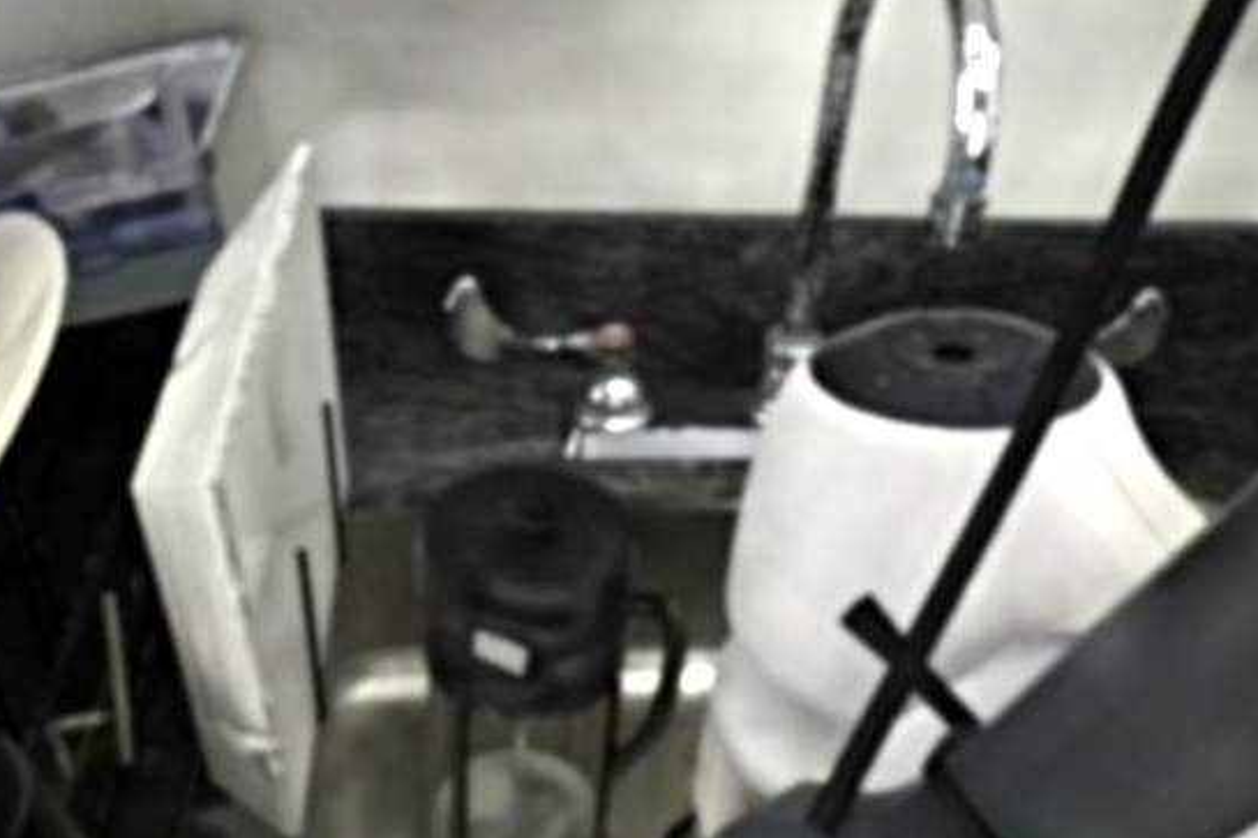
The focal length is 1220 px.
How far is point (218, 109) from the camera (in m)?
0.523
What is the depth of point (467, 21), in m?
0.647
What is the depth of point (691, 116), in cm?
68.7
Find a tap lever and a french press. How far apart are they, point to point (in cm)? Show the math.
Tap lever: at (467, 303), depth ≈ 62.5 cm
French press: at (518, 765), depth ≈ 53.5 cm
Gap across the image ≈ 21.7 cm
Depth gap = 62.5 − 53.5 = 9.0 cm
Total distance = √(gap across the image² + depth gap²) = √(21.7² + 9.0²) = 23.5 cm
